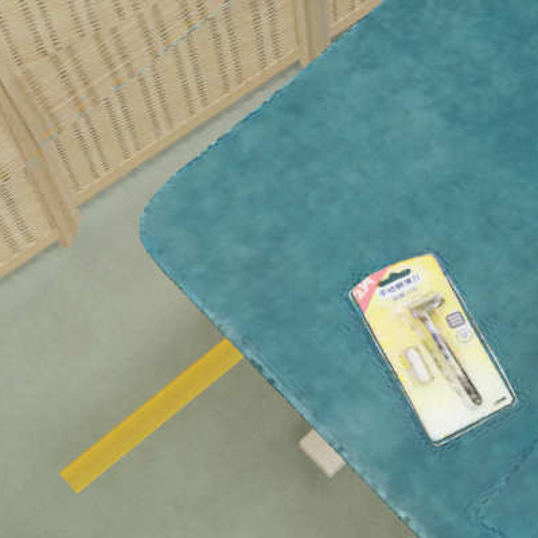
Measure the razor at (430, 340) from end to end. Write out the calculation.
Physical span ≈ 19.6 cm
Edges: (388, 265), (478, 425)
Apparent span = √((478 − 388)² + (425 − 265)²) = 184 px
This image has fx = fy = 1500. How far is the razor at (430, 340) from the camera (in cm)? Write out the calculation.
Distance from the camera = focal length × physical span / apparent span = 1500 × 19.6 / 184 = 159.8 cm
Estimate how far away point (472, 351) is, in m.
1.564
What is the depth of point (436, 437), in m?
1.534
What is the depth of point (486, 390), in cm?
154.9
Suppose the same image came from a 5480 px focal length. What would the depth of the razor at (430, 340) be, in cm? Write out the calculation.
Distance from the camera = focal length × physical span / apparent span = 5480 × 19.6 / 184 = 583.7 cm
